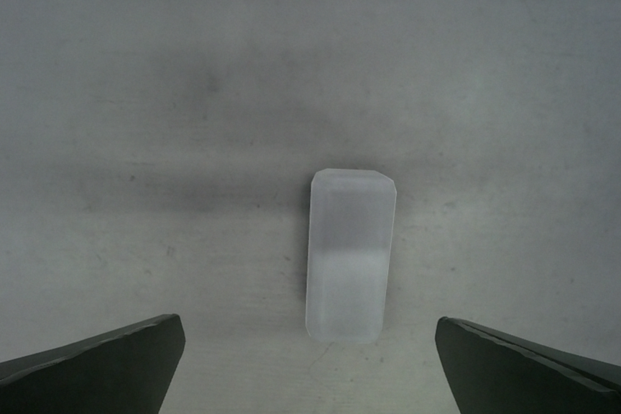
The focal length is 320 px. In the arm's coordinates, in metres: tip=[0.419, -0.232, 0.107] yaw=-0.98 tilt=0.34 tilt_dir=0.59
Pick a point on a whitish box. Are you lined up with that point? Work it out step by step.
Whitish box: at (365, 244)
Spot straight below the gripper: (310, 244)
Offset right in the picture ≈ 0.026 m
Offset up in the picture ≈ 0.002 m
Picture right, in the arm's axes = (cos(yaw), sin(yaw)) = (cos(-0.98), sin(-0.98)) = (0.557, -0.830)
Picture up, in the arm's axes = (-sin(yaw), cos(yaw)) = (0.830, 0.557)
Move = offset right × picture right + offset up × picture up = 0.026 × (0.557, -0.830) + 0.002 × (0.830, 0.557) = (0.016, -0.020) m
New position = tip + move = (0.419, -0.232) + (0.016, -0.020) = (0.435, -0.252) m
Distance to move = √(0.016² + (-0.020)²) = 0.026 m
Lined up (within 0.02 m)? 0.026 ≥ 0.02, so no
